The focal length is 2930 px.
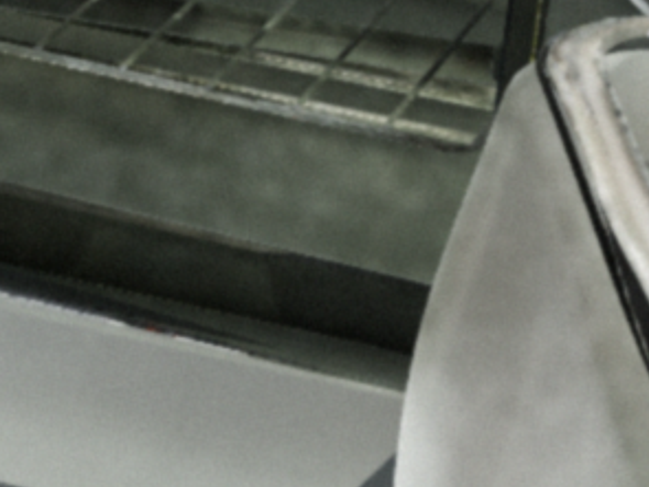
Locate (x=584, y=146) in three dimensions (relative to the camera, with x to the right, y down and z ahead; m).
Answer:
(0.044, -0.017, 0.502)

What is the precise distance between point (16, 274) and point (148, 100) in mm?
100

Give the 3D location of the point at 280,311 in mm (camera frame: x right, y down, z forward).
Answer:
(-11, 17, 746)

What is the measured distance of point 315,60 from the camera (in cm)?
86.7

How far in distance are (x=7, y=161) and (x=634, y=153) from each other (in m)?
0.323

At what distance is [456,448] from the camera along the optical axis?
532 mm

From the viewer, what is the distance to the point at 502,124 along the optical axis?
1.773 ft

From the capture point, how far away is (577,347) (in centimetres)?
47.3

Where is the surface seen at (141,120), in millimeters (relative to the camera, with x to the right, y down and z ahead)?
(-52, -35, 832)

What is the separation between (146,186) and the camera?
787mm

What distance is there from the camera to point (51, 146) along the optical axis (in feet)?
2.643

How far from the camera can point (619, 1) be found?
27.29 inches

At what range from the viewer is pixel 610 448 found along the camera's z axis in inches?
17.52

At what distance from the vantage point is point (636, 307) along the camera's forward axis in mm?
597

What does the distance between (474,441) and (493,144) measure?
5.8 cm
